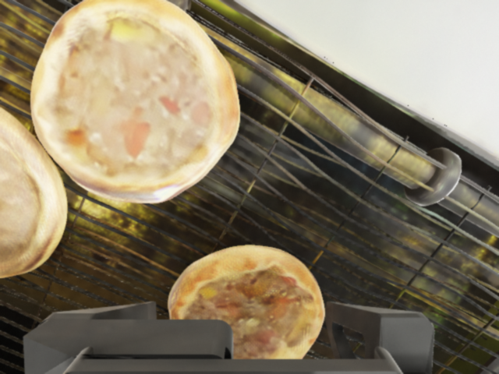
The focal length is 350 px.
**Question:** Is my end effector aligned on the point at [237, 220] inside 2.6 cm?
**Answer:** No

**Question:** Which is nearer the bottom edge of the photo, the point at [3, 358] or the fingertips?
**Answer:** The point at [3, 358]

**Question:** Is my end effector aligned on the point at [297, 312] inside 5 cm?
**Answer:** Yes

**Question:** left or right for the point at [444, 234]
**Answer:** right

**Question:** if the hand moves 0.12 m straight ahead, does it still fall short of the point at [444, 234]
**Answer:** No

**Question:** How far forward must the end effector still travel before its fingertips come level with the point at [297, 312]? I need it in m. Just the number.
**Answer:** 0.019

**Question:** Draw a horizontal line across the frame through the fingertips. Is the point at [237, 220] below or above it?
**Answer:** Above

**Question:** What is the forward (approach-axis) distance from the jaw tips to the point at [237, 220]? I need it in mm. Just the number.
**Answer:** 70

